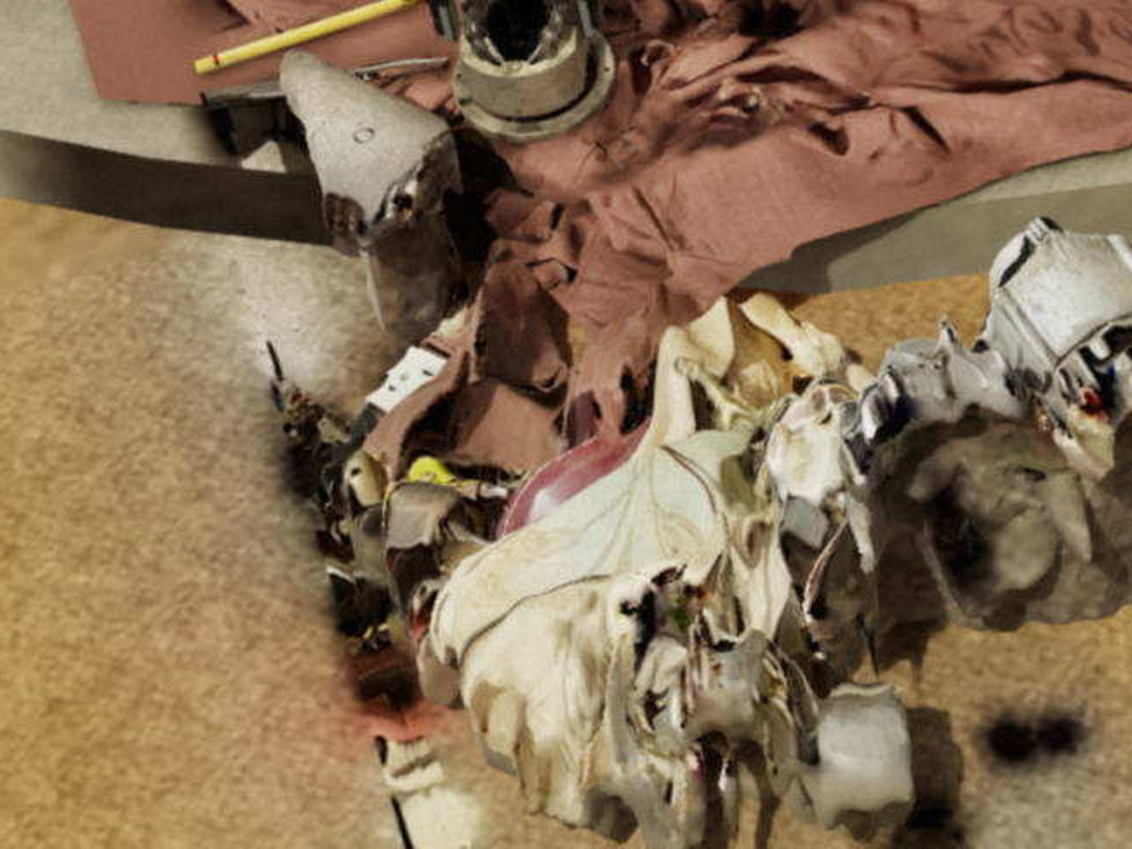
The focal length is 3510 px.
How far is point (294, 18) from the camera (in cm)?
244.8
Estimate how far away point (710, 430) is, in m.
2.193
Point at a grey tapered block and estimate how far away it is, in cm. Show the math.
Position in the image: (378, 199)
Edge pixels: (311, 156), (436, 115)
Size in the image = sqrt((436 - 311)^2 + (156 - 115)^2) = 132 px
Physical size ≈ 8.5 cm
Depth = focal length * physical size / size in the image = 3510 * 8.5 / 132 = 226.0 cm
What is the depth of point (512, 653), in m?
2.076
